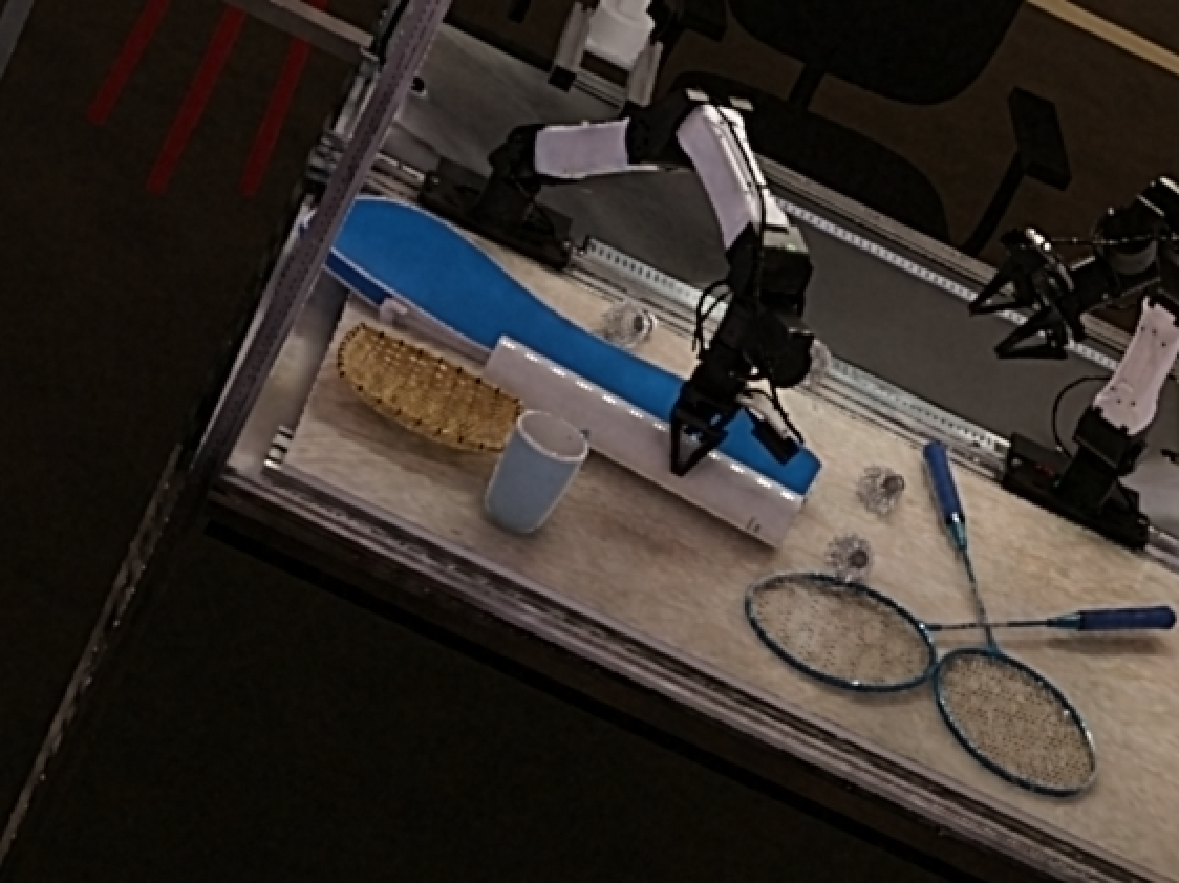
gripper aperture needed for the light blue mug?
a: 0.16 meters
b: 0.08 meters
b

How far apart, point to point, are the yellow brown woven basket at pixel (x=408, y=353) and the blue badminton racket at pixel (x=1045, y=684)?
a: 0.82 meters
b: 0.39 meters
a

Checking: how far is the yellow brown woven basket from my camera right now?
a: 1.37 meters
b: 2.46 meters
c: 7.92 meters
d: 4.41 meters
d

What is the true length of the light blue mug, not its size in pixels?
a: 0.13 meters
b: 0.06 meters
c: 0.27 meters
a

